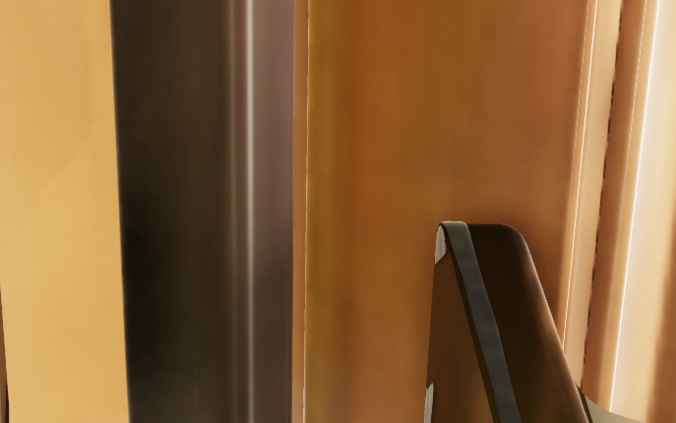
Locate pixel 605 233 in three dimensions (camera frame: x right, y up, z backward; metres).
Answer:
(0.022, -0.002, -0.125)

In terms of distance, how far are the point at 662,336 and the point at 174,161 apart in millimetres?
51

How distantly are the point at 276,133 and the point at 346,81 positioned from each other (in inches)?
1.27

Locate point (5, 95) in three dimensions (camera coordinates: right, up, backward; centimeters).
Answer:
(-4.1, 1.4, -17.9)

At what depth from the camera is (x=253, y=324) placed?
107 millimetres

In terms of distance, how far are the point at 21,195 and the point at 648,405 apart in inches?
3.38

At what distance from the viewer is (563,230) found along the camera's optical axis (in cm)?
12.2

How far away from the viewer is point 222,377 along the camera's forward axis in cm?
10.8

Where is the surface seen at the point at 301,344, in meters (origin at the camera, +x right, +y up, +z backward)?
(-0.004, -0.014, -0.156)

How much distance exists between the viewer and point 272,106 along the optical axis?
0.101 metres

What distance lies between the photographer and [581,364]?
0.130m

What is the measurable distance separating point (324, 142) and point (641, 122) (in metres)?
0.031

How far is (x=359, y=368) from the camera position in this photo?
14.4 cm

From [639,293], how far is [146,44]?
50 mm

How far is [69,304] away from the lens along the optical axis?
184mm

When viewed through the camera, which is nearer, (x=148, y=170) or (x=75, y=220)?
(x=148, y=170)

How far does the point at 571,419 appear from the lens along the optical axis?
0.092 meters

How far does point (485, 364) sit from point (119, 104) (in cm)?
3.2

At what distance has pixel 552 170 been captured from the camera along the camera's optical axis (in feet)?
0.396
